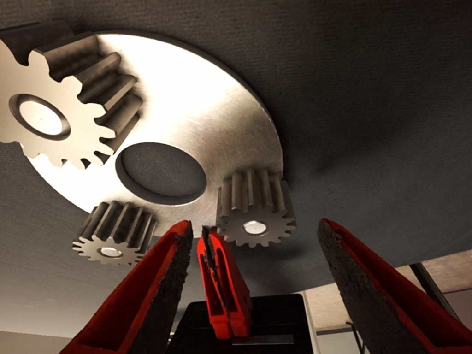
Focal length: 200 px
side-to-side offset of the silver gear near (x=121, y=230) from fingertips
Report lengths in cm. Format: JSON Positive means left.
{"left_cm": 7.9}
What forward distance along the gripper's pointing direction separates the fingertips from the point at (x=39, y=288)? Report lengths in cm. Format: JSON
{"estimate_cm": 9.9}
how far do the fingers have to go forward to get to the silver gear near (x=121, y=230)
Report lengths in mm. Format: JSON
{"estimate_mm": 12}
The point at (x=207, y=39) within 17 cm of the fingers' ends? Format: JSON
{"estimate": true}
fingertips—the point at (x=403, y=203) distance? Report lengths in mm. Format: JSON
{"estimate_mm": 118}
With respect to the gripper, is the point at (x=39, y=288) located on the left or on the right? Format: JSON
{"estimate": "left"}
